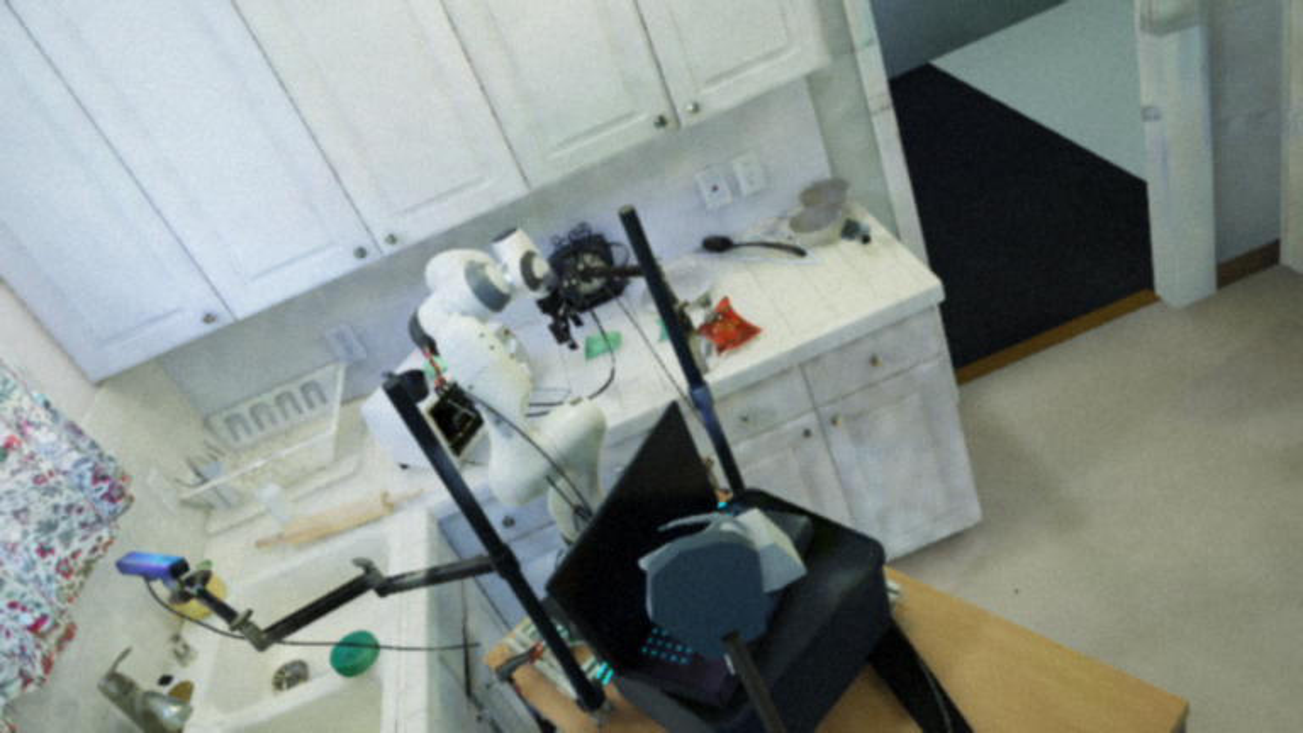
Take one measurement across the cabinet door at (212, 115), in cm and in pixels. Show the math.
Actual span ≈ 38.5 cm
Endpoints: (132, 174), (274, 71)
Span in the image = √((274 - 132)² + (174 - 71)²) = 175 px
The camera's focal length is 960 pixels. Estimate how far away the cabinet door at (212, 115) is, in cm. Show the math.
Depth = focal length · actual span / span in the image = 960 · 38.5 / 175 = 211.2 cm
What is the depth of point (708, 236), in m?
2.764
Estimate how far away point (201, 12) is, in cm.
194.3
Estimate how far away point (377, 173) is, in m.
2.180
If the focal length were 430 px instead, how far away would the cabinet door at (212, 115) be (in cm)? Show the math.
Depth = focal length · actual span / span in the image = 430 · 38.5 / 175 = 94.6 cm
